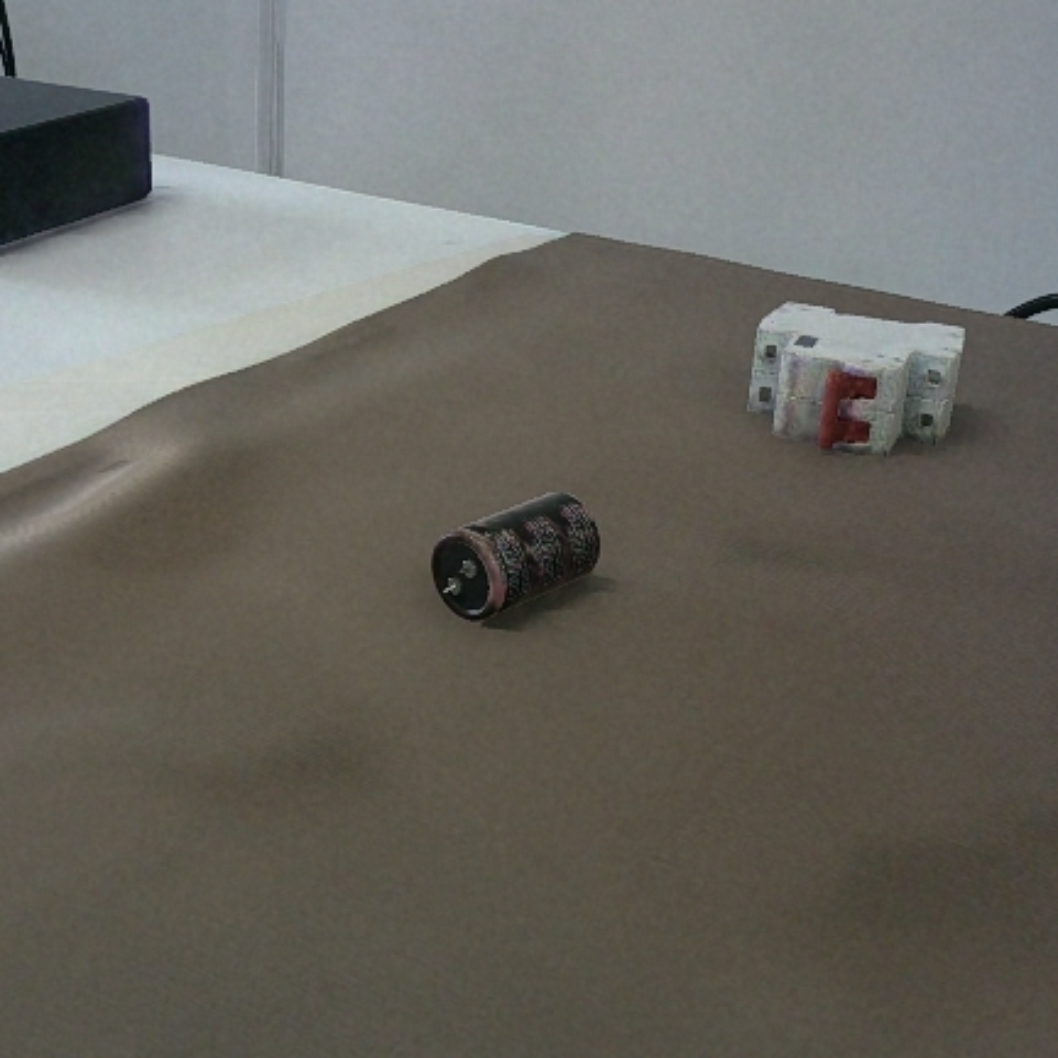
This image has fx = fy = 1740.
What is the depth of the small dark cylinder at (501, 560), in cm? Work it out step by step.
Physical size ~ 5.5 cm
Opposite edges: (435, 588), (594, 522)
Size in the image = sqrt((594 - 435)**2 + (588 - 522)**2) = 172 px
Depth = focal length * physical size / size in the image = 1740 * 5.5 / 172 = 55.6 cm
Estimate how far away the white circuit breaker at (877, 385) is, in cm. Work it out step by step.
Physical size ~ 7.8 cm
Opposite edges: (752, 367), (952, 397)
Size in the image = sqrt((952 - 752)**2 + (397 - 367)**2) = 202 px
Depth = focal length * physical size / size in the image = 1740 * 7.8 / 202 = 67.2 cm
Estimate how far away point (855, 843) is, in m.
0.435
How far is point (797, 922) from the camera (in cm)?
40.4
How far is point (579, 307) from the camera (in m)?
0.833
